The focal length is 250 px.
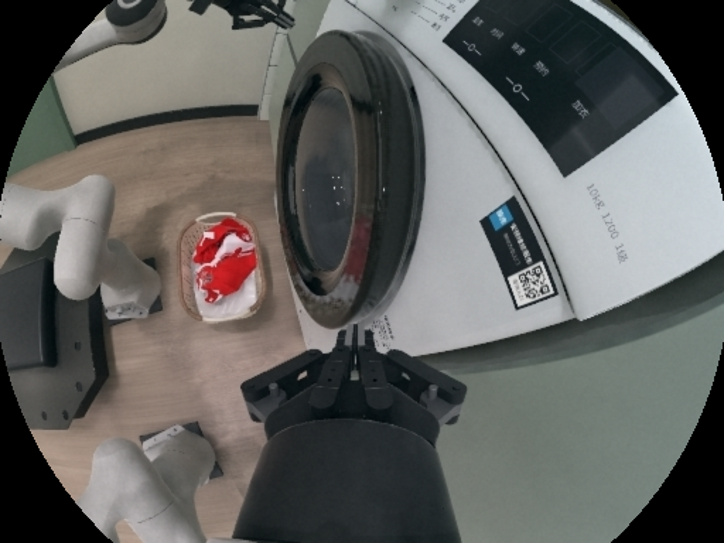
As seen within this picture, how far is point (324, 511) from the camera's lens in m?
0.040

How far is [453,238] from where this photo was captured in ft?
0.597

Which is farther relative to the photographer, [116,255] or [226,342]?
[226,342]

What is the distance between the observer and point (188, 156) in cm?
77.5

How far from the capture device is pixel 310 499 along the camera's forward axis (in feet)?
0.144

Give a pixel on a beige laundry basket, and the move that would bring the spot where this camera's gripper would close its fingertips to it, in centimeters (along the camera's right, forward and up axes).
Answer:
(187, 290), offset (-45.3, 35.5, 0.4)

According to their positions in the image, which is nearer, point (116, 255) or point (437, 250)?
point (437, 250)

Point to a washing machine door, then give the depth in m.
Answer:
(341, 193), 0.316 m

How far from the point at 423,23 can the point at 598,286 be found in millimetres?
243

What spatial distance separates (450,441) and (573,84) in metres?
0.324

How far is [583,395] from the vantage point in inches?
4.10

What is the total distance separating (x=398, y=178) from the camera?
0.634 feet

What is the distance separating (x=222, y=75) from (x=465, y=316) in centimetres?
119.5

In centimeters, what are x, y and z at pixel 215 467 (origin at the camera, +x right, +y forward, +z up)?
(-39.5, 45.9, -52.9)

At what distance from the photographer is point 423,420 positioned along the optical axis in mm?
100

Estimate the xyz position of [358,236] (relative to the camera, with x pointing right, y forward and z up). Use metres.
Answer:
(-0.003, 0.241, 0.033)

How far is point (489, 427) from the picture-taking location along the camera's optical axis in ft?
0.577

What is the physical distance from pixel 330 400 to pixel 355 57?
0.278m

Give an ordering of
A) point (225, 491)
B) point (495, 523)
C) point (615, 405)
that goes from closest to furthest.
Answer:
point (615, 405) < point (495, 523) < point (225, 491)
